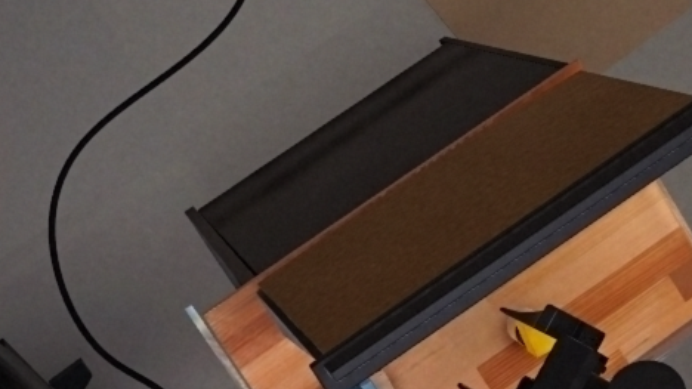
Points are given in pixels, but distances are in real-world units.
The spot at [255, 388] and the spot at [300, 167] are 0.4 m apart.
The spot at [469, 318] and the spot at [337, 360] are 0.4 m apart.
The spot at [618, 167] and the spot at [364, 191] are 0.5 m apart.
